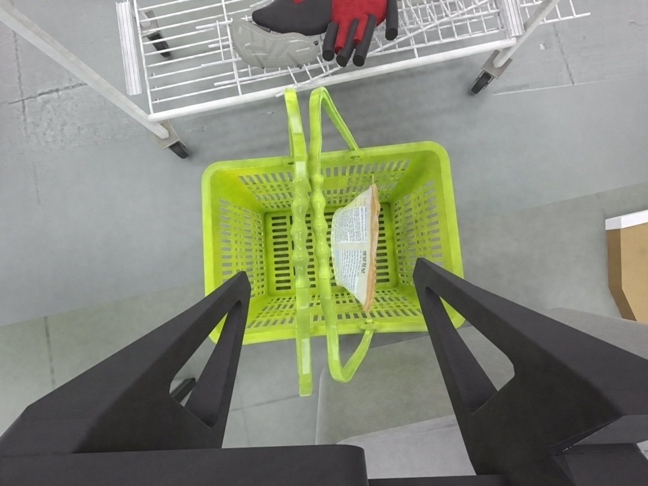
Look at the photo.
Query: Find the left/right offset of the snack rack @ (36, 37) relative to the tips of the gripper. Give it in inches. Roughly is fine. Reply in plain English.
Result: Lining my fingers up with the snack rack @ (36, 37) takes a sideways move of 13 in to the left.
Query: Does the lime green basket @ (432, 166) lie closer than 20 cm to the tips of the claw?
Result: Nope
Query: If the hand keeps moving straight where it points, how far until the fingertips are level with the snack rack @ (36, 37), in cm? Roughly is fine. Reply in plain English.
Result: Along the tool axis, the snack rack @ (36, 37) sits beyond the tool tip by 25 cm.
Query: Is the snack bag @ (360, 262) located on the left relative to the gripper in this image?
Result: Nope
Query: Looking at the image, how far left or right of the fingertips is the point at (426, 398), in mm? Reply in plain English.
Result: To line the gripper up with the point at (426, 398), it needs to move 111 mm to the right.
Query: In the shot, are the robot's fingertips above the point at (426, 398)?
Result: Yep.
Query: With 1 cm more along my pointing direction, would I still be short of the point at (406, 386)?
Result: Yep
